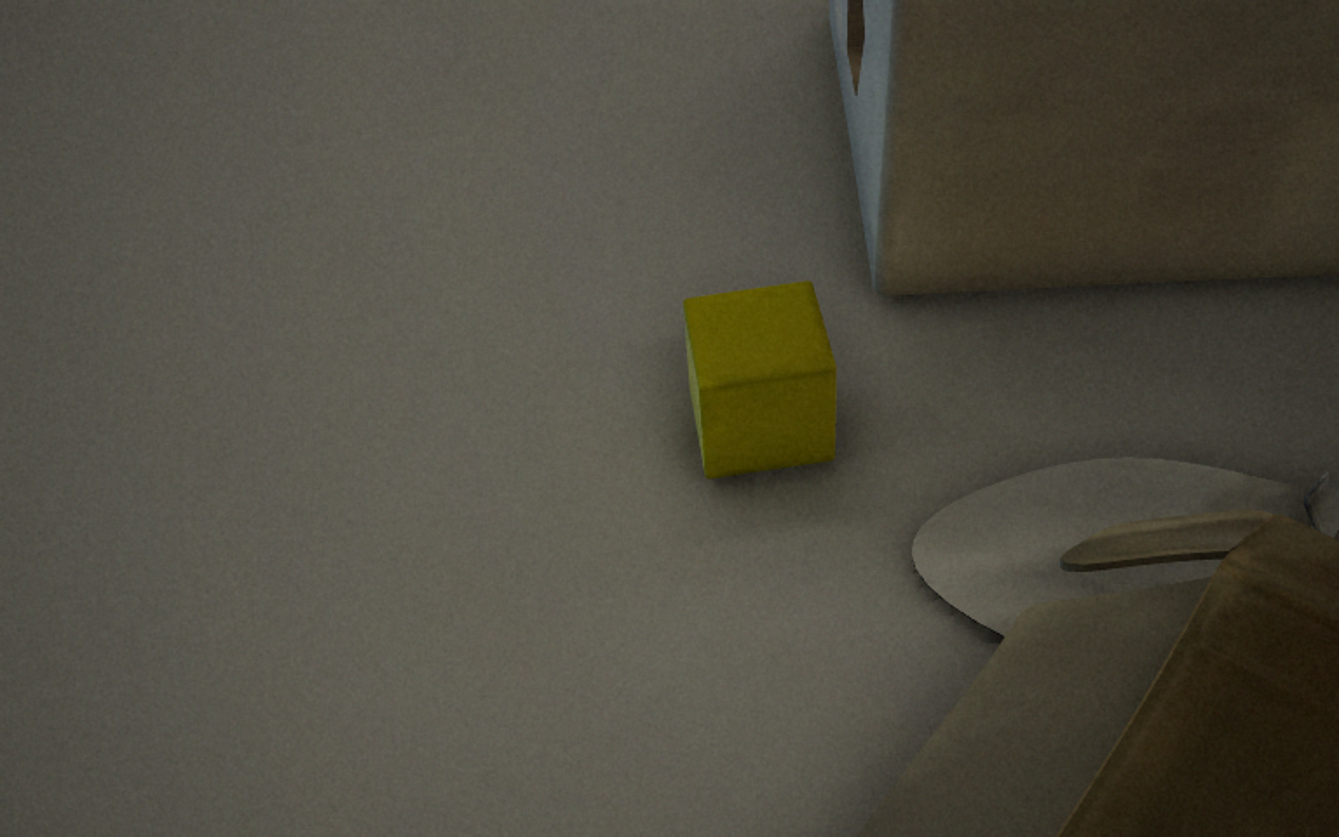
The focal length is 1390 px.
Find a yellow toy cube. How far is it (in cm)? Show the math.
Pixel: (754, 428)
Opposite edges: (750, 289), (776, 468)
Size in the image = √((776 − 750)² + (468 − 289)²) = 181 px
True size ≈ 4.1 cm
Distance = focal length × true size ÷ size in the image = 1390 × 4.1 ÷ 181 = 31.5 cm
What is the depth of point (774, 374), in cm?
29.6
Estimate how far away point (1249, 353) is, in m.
0.336
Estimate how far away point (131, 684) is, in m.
0.286
